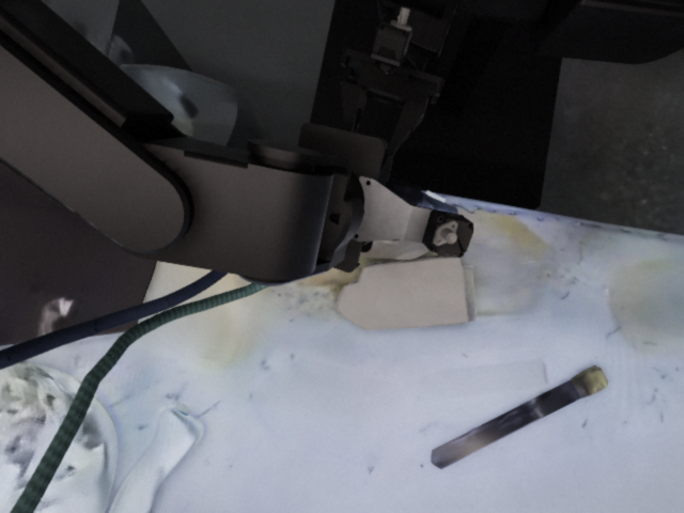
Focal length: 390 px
- depth order the long dark blade at pixel (550,403) vs the point at (97,325) - farther: long dark blade at pixel (550,403)
- range to the white cloth at pixel (155,463) (cm): 44.8
- camera-to-point at (212,326) distance (cm): 47.8
- straight-line distance the white cloth at pixel (155,463) to the point at (517,299) (cm): 46.2
- nearer of the point at (238,266) and the beige cardboard template at pixel (393,288): point at (238,266)
- the point at (517,299) depth (cm): 46.8
